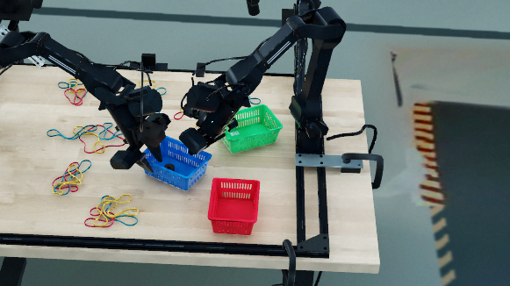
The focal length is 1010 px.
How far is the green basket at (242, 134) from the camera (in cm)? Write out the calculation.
True span ≈ 11.1 cm
Edges: (245, 108), (256, 147)
Span in pixels = √((256 - 245)² + (147 - 108)²) = 41 px
Distance = focal length × true span / span in pixels = 1010 × 11.1 / 41 = 273.4 cm
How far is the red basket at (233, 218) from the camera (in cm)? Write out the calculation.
True span ≈ 11.5 cm
Edges: (209, 204), (257, 208)
Span in pixels = √((257 - 209)² + (208 - 204)²) = 48 px
Distance = focal length × true span / span in pixels = 1010 × 11.5 / 48 = 242.0 cm
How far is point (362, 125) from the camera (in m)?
2.745
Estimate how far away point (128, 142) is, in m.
2.452
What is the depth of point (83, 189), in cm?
251.4
